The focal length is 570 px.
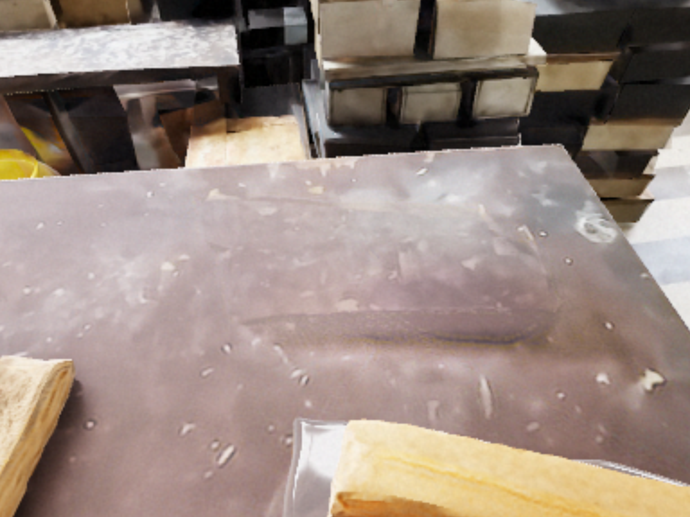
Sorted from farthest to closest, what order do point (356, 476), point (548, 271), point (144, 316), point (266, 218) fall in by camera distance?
point (266, 218) > point (548, 271) > point (144, 316) > point (356, 476)

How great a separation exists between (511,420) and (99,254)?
0.264 m

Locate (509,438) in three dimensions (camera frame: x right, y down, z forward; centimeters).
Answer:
(8.0, 8.8, 28.4)

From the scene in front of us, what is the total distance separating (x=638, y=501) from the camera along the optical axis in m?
0.220

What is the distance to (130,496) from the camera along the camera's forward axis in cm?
25.6

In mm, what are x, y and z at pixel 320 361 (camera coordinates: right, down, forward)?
(-14, 56, 309)

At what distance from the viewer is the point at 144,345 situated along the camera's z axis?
0.312 m

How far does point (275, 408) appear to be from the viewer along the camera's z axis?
289mm

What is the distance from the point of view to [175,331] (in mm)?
319

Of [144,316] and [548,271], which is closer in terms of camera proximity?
[144,316]

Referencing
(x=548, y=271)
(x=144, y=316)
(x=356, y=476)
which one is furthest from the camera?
(x=548, y=271)

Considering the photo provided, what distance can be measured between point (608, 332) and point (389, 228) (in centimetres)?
14.4

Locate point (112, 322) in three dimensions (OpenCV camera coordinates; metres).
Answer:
(-0.134, 0.037, 0.322)

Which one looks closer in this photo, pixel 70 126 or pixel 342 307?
pixel 342 307

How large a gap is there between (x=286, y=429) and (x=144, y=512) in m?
0.074

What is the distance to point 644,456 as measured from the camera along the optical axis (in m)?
0.281

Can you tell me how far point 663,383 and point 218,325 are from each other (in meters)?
0.242

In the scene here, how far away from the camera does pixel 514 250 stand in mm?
373

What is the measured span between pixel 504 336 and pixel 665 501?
119mm

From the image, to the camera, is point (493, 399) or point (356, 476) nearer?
point (356, 476)

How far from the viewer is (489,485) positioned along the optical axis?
8.70 inches

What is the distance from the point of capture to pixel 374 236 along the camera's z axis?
0.377 meters

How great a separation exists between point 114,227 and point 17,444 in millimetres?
165
